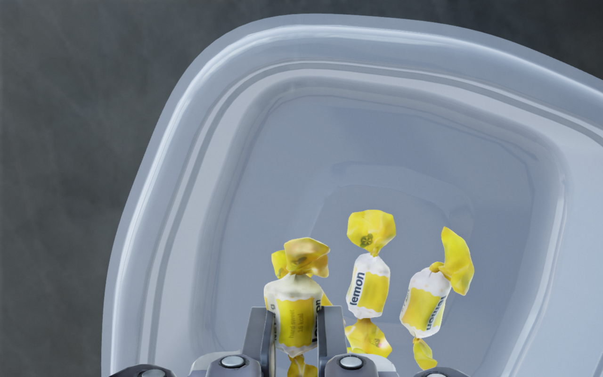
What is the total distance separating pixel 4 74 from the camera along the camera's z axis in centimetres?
25.2

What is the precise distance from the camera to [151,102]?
254 millimetres

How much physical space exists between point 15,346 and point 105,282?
0.150 feet

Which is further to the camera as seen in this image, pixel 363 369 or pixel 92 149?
pixel 92 149

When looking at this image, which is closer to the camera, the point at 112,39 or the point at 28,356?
the point at 112,39

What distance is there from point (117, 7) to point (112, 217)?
0.254 ft

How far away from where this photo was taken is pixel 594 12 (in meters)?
0.25

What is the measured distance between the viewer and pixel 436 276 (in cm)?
25.3

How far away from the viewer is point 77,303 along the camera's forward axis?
27.1 centimetres

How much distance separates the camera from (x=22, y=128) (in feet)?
0.84

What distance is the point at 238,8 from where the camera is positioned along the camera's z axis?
247 millimetres

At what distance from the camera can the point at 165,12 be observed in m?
0.25

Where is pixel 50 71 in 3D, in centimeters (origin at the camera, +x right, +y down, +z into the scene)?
(-9.1, -4.2, 25.1)

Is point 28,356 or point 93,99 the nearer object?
point 93,99

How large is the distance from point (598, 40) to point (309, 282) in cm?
14.3

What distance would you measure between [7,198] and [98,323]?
0.194 feet

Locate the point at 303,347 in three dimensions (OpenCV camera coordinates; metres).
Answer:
(0.001, 0.044, 0.193)
